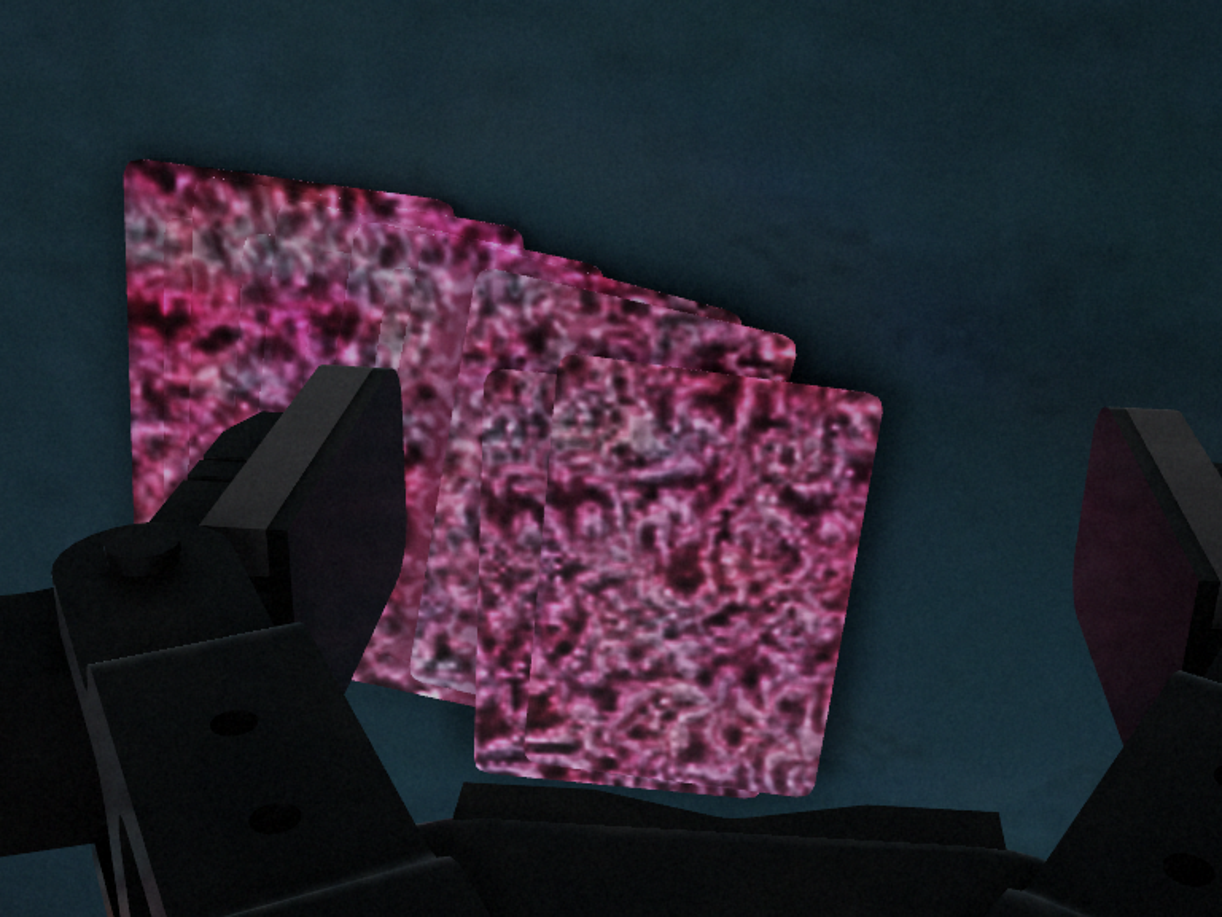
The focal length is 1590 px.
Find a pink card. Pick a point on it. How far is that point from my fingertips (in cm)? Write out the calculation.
Where the fingertips would meet: pixel (742, 479), depth ≈ 15.6 cm
Pink card: pixel (673, 674), depth ≈ 30.0 cm
Ahead = object depth − fingertip depth = 30.0 − 15.6 = 14.4 cm
Right of the fingertips ≈ -1.1 cm
Down from the fingertips ≈ 3.9 cm
Straight-line distance = √(ahead² + right² + down²) = √(14.4² + (-1.1)² + 3.9²) = 15.0 cm
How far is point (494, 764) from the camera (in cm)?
31.3
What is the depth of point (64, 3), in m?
0.263
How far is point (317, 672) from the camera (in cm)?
8.9
